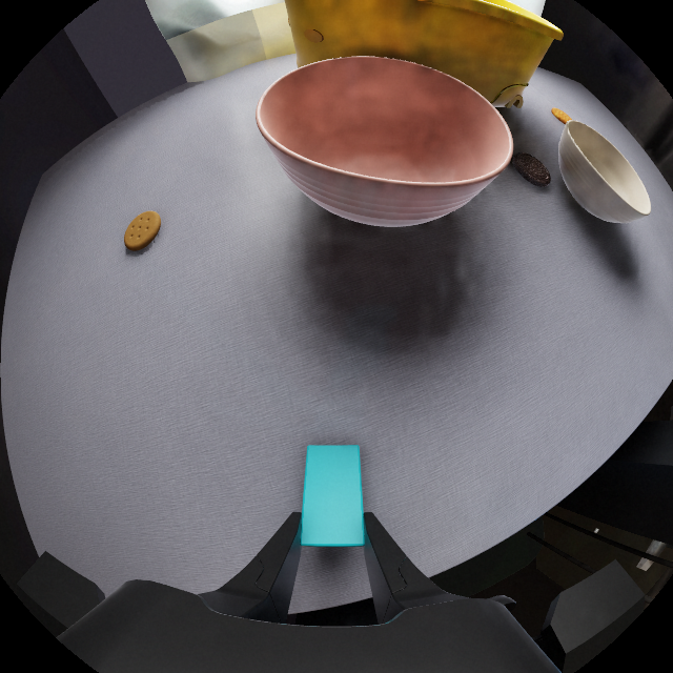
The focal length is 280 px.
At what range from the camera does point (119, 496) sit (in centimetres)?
14.0

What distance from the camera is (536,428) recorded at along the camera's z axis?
14.9cm

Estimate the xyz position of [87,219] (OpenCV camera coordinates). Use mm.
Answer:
(-259, -122, 197)

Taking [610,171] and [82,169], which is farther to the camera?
[82,169]

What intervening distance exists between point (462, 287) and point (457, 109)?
134mm

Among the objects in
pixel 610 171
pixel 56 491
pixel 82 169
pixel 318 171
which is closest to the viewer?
pixel 318 171

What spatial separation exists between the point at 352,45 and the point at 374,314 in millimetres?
217

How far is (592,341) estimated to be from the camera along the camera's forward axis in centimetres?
16.2

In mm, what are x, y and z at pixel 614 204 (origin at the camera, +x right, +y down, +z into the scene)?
(236, -112, 138)

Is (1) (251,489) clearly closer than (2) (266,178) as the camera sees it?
Yes

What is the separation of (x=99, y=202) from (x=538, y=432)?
44.0 cm

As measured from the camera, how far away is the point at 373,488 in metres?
0.145

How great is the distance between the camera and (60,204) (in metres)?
0.209

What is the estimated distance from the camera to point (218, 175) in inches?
7.82

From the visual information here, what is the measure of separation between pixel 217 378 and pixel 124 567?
18.7 cm

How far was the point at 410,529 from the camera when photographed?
0.453 ft

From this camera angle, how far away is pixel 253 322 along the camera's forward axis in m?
0.168
